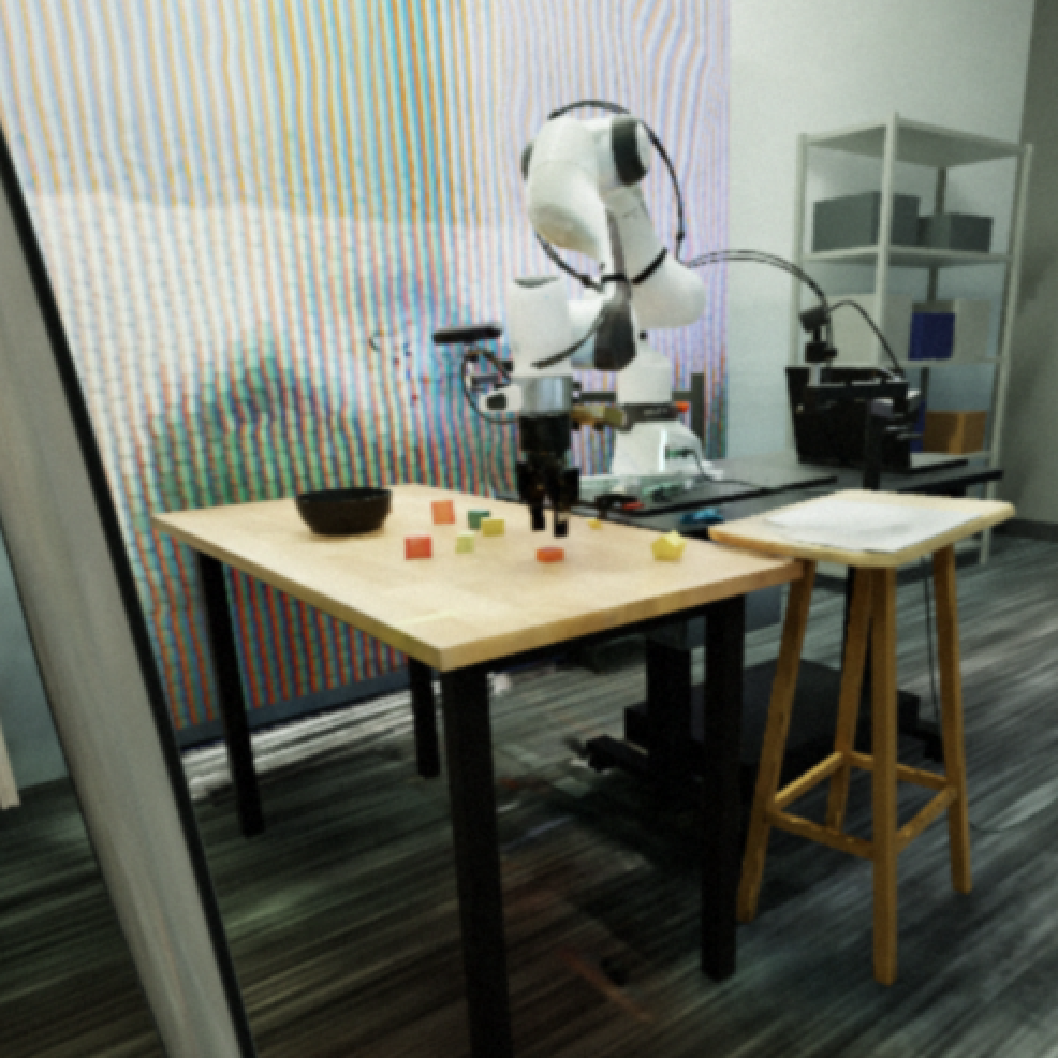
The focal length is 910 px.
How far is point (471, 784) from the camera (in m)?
1.118
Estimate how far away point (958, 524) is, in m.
1.380
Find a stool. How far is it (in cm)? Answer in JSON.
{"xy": [883, 606], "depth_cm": 141.5}
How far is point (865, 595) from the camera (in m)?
1.703
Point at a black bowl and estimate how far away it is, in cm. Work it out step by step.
Pixel: (368, 509)
Opposite edges: (298, 511), (390, 511)
Apparent size = 390 − 298 = 92 px
Physical size ≈ 15.5 cm
Depth = focal length × physical size ÷ apparent size = 910 × 15.5 ÷ 92 = 153.3 cm
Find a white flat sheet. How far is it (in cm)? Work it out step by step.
Pixel: (908, 526)
Opposite edges: (768, 518), (939, 534)
Apparent size = √((939 − 768)² + (534 − 518)²) = 172 px
Physical size ≈ 27.0 cm
Depth = focal length × physical size ÷ apparent size = 910 × 27.0 ÷ 172 = 142.8 cm
